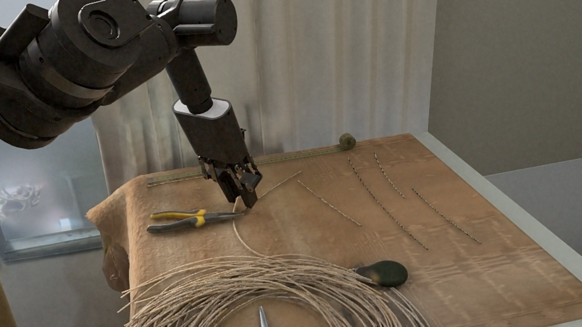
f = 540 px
Question: Length of the straight line joining pixel (335, 216) and the green measuring tape @ (346, 143)?
Answer: About 250 millimeters.

Question: Need depth of the green measuring tape @ (346, 143) from the camera.
Answer: About 1132 millimeters.

Question: Pick the nearer of pixel (430, 156) and pixel (335, 216).
Answer: Pixel (335, 216).

